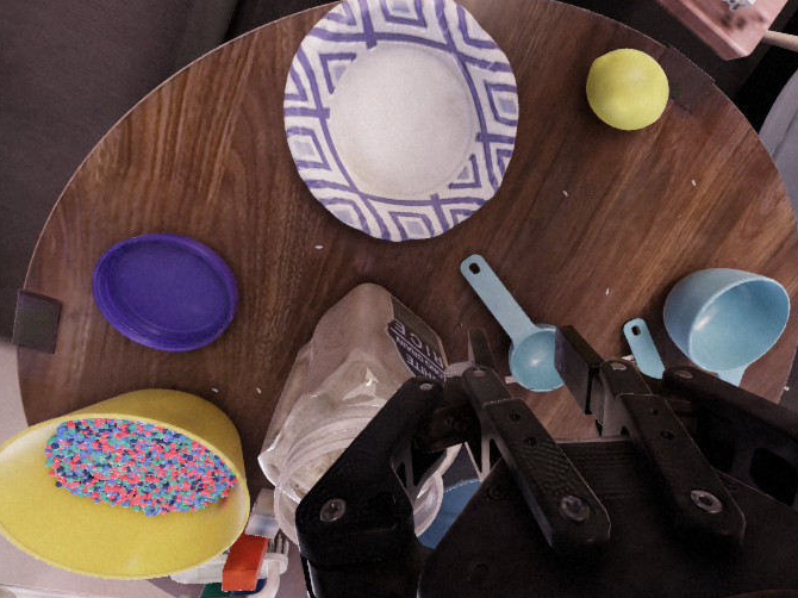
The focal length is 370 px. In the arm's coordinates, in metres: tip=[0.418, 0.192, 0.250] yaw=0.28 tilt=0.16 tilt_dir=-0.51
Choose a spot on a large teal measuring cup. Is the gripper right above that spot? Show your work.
Large teal measuring cup: at (753, 305)
Spot straight below the gripper: (459, 247)
Offset right in the picture ≈ 0.269 m
Offset up in the picture ≈ -0.067 m
Picture right, in the arm's axes = (cos(yaw), sin(yaw)) = (cos(0.28), sin(0.28)) = (0.961, 0.276)
Picture up, in the arm's axes = (-sin(yaw), cos(yaw)) = (-0.276, 0.961)
Move = offset right × picture right + offset up × picture up = 0.269 × (0.961, 0.276) + (-0.067) × (-0.276, 0.961) = (0.277, 0.010) m
Goal = tip + move = (0.418, 0.192) + (0.277, 0.010) = (0.695, 0.202) m
Distance to move = √(0.277² + 0.010²) = 0.277 m
Lined up (within 0.02 m)? 0.277 ≥ 0.02, so no
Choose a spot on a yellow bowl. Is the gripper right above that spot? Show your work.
Yellow bowl: at (18, 493)
Spot straight below the gripper: (459, 247)
Offset right in the picture ≈ -0.351 m
Offset up in the picture ≈ -0.153 m
Picture right, in the arm's axes = (cos(yaw), sin(yaw)) = (cos(0.28), sin(0.28)) = (0.961, 0.276)
Picture up, in the arm's axes = (-sin(yaw), cos(yaw)) = (-0.276, 0.961)
Move = offset right × picture right + offset up × picture up = -0.351 × (0.961, 0.276) + (-0.153) × (-0.276, 0.961) = (-0.295, -0.244) m
Goal = tip + move = (0.418, 0.192) + (-0.295, -0.244) = (0.123, -0.052) m
Distance to move = √((-0.295)² + (-0.244)²) = 0.383 m
Lined up (within 0.02 m)? 0.383 ≥ 0.02, so no
